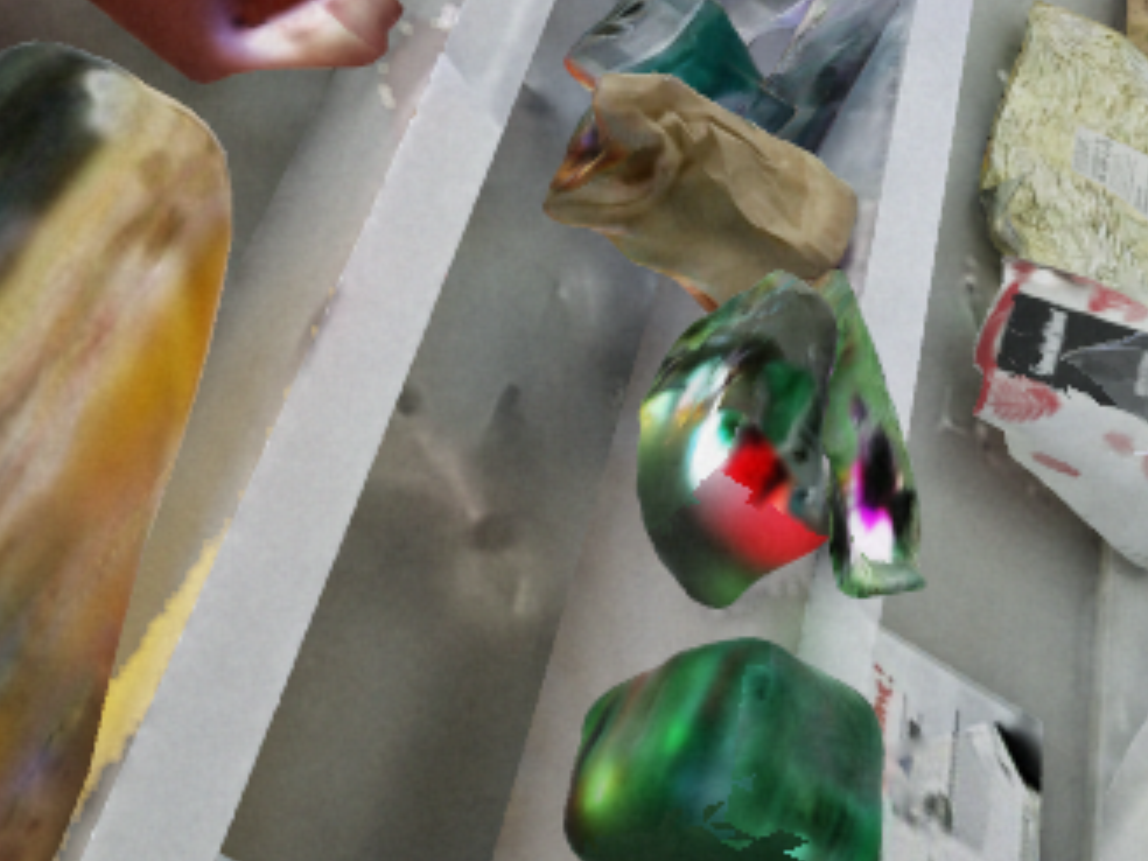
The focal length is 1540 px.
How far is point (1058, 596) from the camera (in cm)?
104.3
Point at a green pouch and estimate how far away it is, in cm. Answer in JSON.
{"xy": [761, 792], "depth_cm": 50.9}
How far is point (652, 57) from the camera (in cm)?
86.2
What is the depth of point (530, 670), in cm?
79.8
